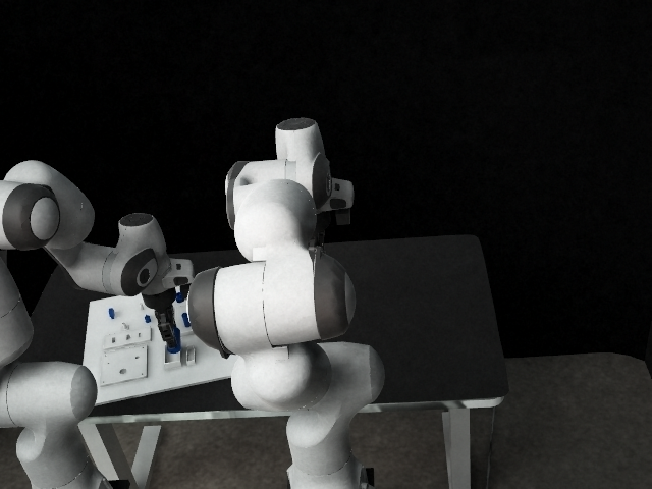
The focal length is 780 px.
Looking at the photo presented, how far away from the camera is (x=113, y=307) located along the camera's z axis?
205.4 cm

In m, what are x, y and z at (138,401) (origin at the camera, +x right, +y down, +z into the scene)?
(-0.429, 0.359, 1.778)

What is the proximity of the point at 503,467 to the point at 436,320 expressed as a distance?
0.820 metres

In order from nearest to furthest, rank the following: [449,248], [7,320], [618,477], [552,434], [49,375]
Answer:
[7,320]
[49,375]
[449,248]
[618,477]
[552,434]

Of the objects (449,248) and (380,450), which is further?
(380,450)

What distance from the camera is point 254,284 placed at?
0.976 metres

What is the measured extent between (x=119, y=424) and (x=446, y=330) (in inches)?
57.00

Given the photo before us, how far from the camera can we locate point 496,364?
5.720ft

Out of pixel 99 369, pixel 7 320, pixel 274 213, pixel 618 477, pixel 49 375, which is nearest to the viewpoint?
pixel 274 213

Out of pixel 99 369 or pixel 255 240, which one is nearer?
pixel 255 240

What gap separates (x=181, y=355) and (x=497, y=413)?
1.225m

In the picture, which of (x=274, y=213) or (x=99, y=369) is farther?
(x=99, y=369)

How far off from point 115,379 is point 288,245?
0.973 metres

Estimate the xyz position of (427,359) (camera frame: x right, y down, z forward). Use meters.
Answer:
(0.231, 0.262, 1.781)

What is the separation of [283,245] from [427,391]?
806 millimetres

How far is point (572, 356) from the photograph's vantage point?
9.151 ft

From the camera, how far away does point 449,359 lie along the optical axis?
177.3cm

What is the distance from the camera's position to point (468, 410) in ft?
6.804

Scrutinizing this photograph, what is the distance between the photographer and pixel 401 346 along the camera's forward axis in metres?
1.822

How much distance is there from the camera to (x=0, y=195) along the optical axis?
1.195 meters

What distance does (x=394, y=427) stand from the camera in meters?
2.623

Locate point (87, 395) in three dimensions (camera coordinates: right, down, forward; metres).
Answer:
(-0.404, 0.256, 1.319)

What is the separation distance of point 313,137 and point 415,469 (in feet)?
4.791
